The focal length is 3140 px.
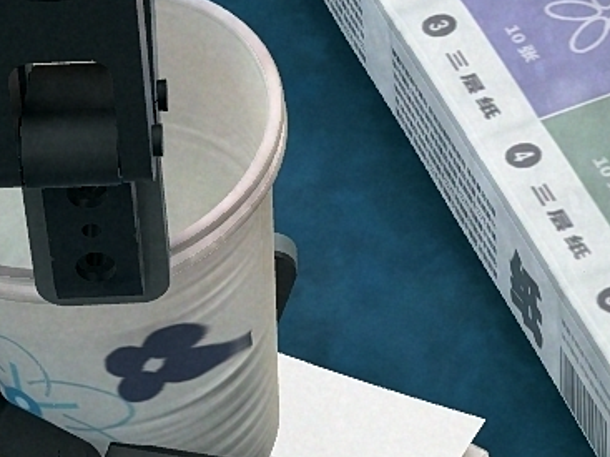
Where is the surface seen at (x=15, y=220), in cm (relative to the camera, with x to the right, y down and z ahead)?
(-5.5, -0.2, 59.8)

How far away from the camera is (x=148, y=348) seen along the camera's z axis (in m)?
0.549

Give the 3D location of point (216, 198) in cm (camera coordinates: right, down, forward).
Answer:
(-1.7, -0.6, 59.6)

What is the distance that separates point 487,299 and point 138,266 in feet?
0.965

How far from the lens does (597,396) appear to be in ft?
2.384

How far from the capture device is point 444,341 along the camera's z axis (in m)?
0.775

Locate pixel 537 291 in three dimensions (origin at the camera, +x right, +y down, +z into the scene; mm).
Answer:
(55, 15, 749)

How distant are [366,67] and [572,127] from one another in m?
0.093

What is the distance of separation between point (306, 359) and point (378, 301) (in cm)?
2.6

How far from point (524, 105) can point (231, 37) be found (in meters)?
0.220

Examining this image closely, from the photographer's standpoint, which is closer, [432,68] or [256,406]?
[256,406]

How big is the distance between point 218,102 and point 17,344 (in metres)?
0.062

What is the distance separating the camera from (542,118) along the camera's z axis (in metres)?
0.769

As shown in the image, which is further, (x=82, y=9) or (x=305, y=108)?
(x=305, y=108)

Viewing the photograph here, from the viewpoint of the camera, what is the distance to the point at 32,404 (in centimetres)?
56.6

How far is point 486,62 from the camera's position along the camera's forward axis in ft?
2.576

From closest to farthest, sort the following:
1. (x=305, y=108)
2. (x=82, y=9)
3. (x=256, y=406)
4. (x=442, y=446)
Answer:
(x=82, y=9)
(x=256, y=406)
(x=442, y=446)
(x=305, y=108)

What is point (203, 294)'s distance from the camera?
54.6cm

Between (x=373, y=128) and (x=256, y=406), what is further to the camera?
(x=373, y=128)

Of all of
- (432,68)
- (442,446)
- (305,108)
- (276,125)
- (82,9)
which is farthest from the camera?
(305,108)

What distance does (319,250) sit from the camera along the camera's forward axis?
80.0cm

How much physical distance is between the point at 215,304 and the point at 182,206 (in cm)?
5.6

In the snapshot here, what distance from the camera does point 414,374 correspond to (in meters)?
0.768
